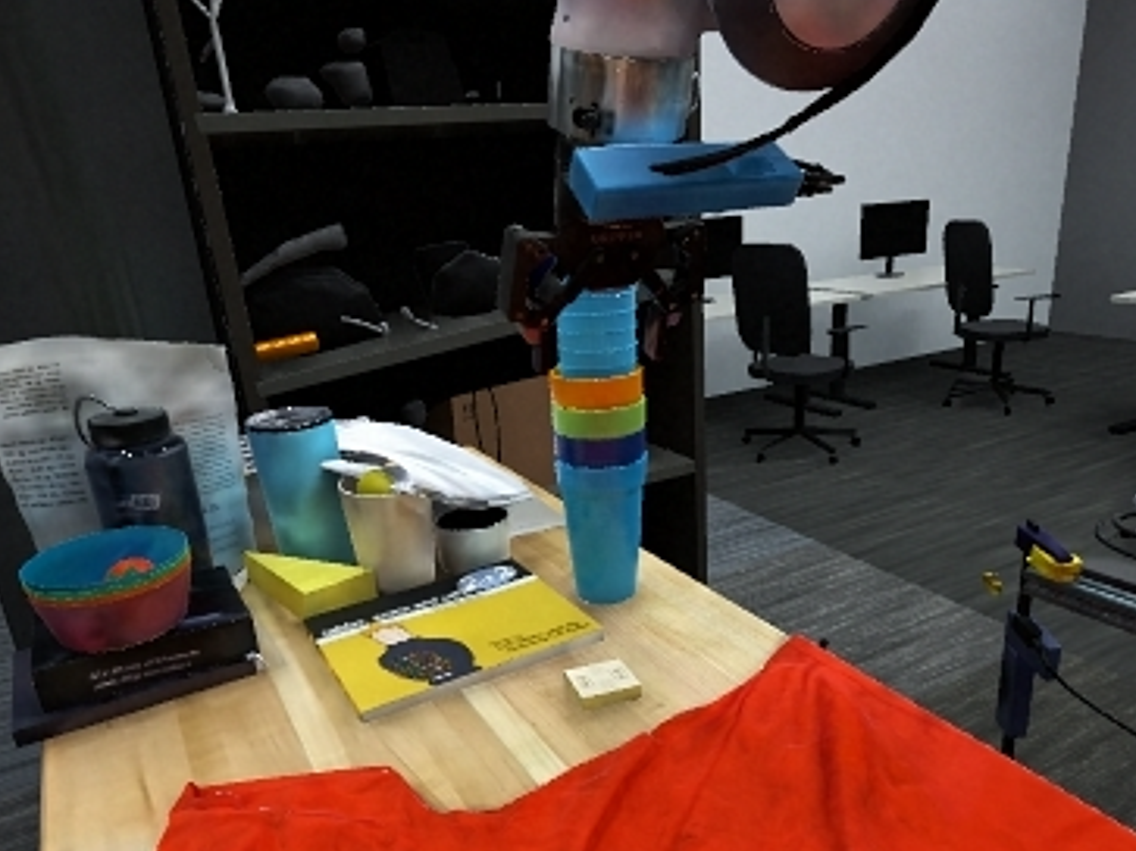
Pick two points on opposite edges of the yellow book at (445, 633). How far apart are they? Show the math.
Physical span ~ 22.6 cm
Opposite edges: (332, 671), (560, 595)
Apparent span = sqrt((560 - 332)**2 + (671 - 595)**2) = 240 px
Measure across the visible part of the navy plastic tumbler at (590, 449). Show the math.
Physical span ~ 8.4 cm
Opposite edges: (554, 451), (644, 448)
Apparent span = sqrt((644 - 554)**2 + (451 - 448)**2) = 90 px
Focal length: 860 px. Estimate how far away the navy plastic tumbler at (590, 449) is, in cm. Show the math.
Distance from the camera = focal length * physical span / apparent span = 860 * 8.4 / 90 = 80.3 cm
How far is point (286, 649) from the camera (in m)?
0.803
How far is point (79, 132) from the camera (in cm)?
122.5
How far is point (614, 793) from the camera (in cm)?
56.9
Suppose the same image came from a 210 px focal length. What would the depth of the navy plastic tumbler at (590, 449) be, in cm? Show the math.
Distance from the camera = focal length * physical span / apparent span = 210 * 8.4 / 90 = 19.6 cm
